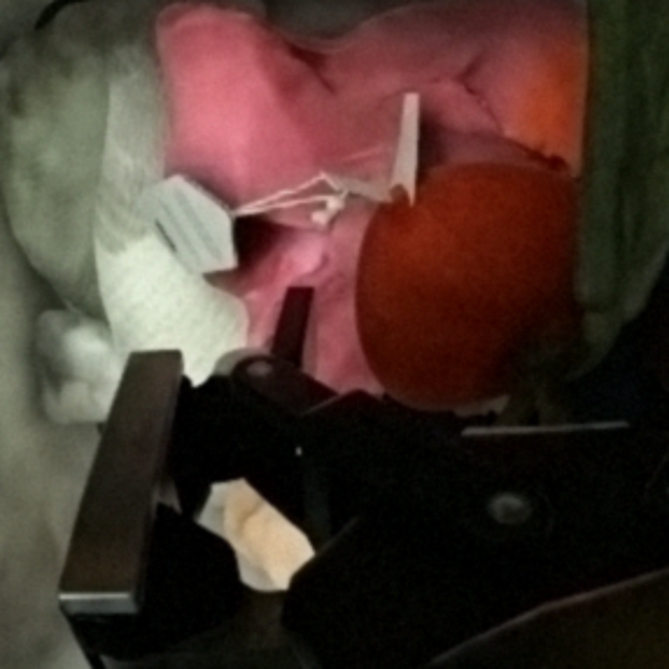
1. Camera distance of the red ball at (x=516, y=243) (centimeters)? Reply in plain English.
From the lens, the red ball at (x=516, y=243) is about 14.0 centimeters away.
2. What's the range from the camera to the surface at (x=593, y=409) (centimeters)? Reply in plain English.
The camera sees the surface at (x=593, y=409) at a depth of 20.3 centimeters.
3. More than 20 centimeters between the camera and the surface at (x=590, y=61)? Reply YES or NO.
NO
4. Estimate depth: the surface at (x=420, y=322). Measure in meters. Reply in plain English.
The range from the camera to the surface at (x=420, y=322) is 0.150 meters.
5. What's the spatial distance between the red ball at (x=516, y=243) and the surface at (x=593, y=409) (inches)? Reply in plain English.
The vector from the red ball at (x=516, y=243) to the surface at (x=593, y=409) has a length of 3.6 inches.
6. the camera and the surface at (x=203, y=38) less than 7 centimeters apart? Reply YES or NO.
NO
